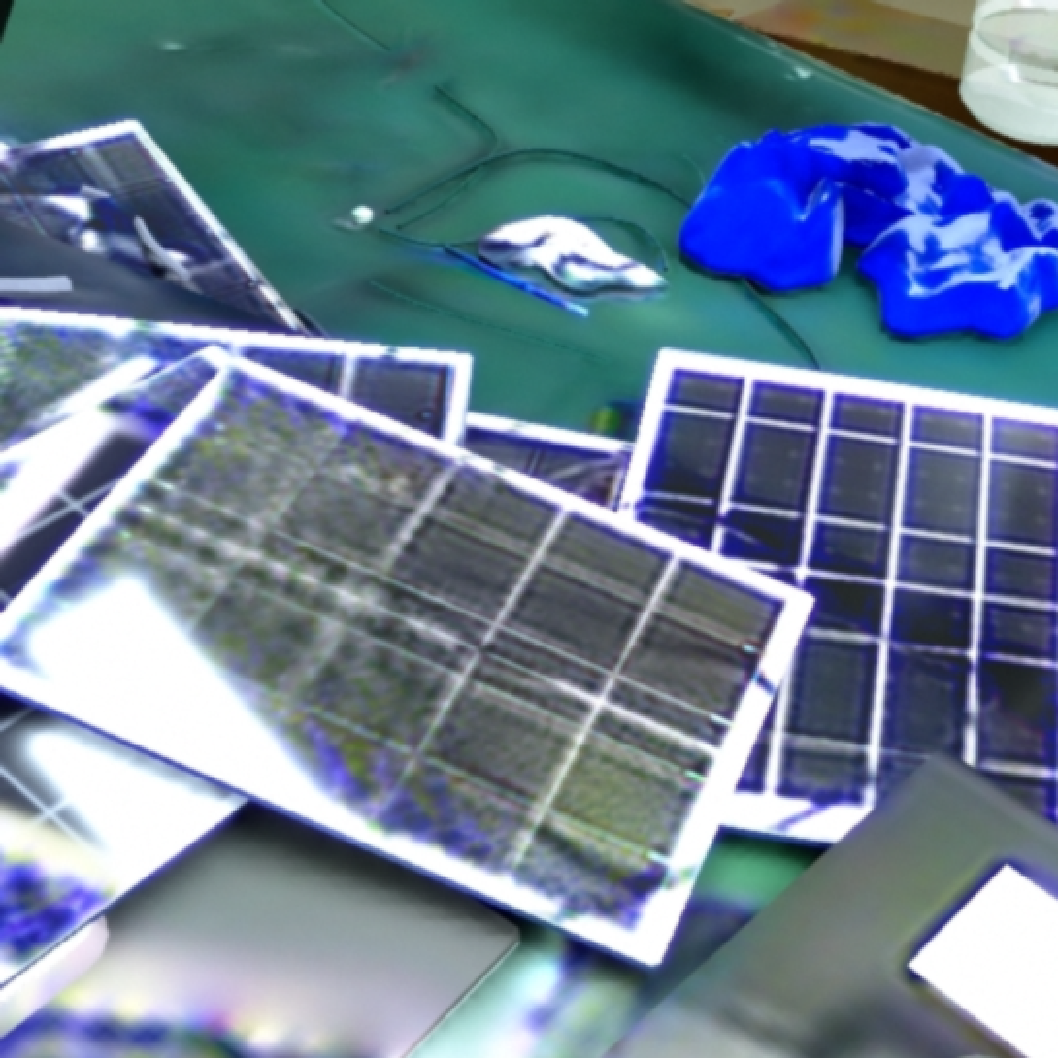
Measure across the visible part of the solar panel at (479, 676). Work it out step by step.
True size ≈ 23.2 cm
Edge pixels: (93, 511), (735, 785)
Size in pixels = sqrt((735 - 93)^2 + (785 - 511)^2) = 698 px
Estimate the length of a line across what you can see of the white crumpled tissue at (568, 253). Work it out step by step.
True size ≈ 9.2 cm
Edge pixels: (491, 229), (671, 286)
Size in pixels = sqrt((671 - 491)^2 + (286 - 229)^2) = 189 px
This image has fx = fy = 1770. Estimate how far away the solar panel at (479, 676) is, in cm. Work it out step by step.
Depth = focal length * true size / size in pixels = 1770 * 23.2 / 698 = 58.8 cm
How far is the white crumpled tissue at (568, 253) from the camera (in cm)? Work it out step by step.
Depth = focal length * true size / size in pixels = 1770 * 9.2 / 189 = 86.2 cm
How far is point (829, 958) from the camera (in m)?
0.529
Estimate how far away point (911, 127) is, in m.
0.980
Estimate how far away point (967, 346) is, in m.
0.814
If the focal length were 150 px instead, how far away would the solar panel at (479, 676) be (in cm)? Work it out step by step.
Depth = focal length * true size / size in pixels = 150 * 23.2 / 698 = 5.0 cm
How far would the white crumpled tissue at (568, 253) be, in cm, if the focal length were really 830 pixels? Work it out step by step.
Depth = focal length * true size / size in pixels = 830 * 9.2 / 189 = 40.4 cm
